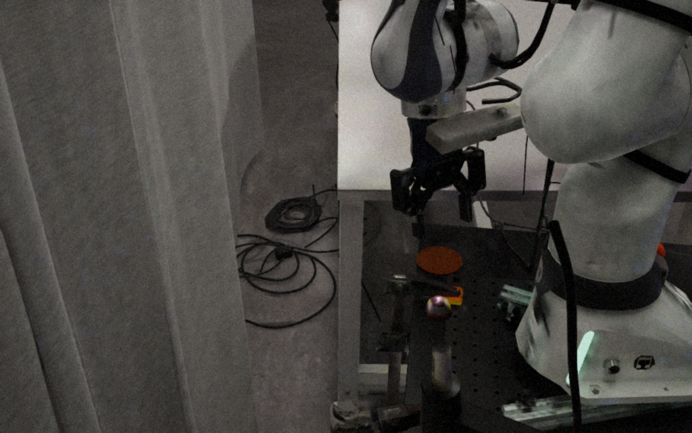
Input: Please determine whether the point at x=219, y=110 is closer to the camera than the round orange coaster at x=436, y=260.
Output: No.
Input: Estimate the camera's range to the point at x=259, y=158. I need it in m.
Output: 3.0 m.
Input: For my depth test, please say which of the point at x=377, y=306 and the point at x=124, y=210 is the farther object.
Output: The point at x=377, y=306.
